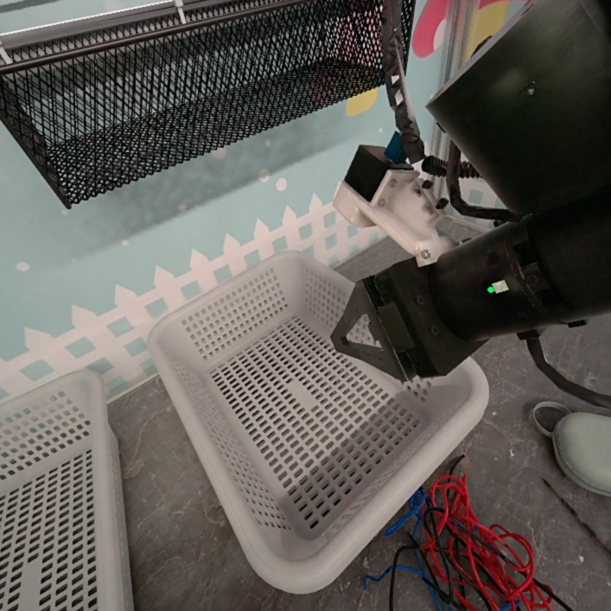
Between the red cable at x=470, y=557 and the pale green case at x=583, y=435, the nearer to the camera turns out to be the red cable.
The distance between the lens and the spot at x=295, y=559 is 23.4 cm.
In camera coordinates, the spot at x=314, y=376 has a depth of 47.7 cm.
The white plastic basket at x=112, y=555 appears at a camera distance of 25.8 cm.
